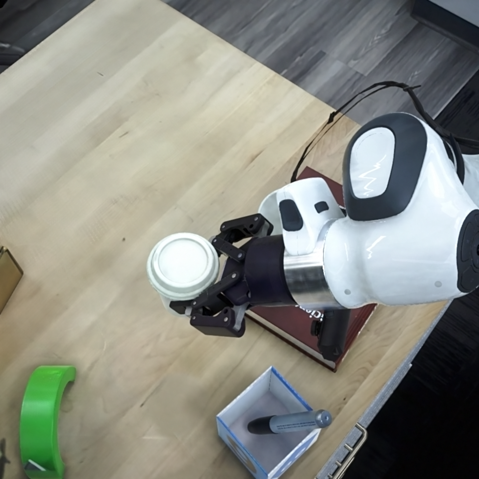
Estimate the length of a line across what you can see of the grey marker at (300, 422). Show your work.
True size ≈ 2.0 cm
Edges: (299, 412), (301, 430)
Apparent size = √((301 - 299)² + (430 - 412)²) = 18 px
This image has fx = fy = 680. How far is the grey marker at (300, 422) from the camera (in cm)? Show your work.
Depth = focal length · true size / apparent size = 680 · 2.0 / 18 = 75.6 cm
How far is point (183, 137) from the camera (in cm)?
110.1
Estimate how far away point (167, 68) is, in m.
1.17
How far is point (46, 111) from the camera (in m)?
1.13
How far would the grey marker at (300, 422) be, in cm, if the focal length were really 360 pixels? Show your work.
Depth = focal length · true size / apparent size = 360 · 2.0 / 18 = 40.0 cm
